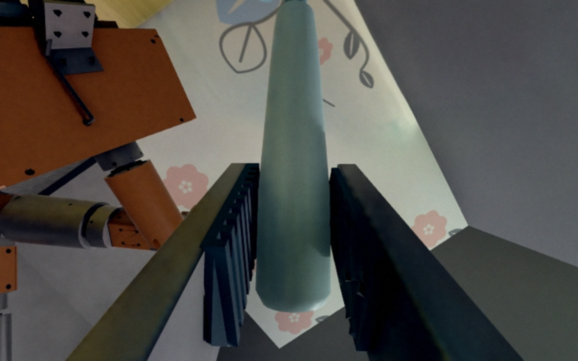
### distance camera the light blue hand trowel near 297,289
5.8 centimeters

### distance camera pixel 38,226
25.2 centimeters

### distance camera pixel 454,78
36.5 centimeters

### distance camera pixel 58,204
26.4 centimeters

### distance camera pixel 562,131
28.1 centimeters

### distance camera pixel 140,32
20.7 centimeters

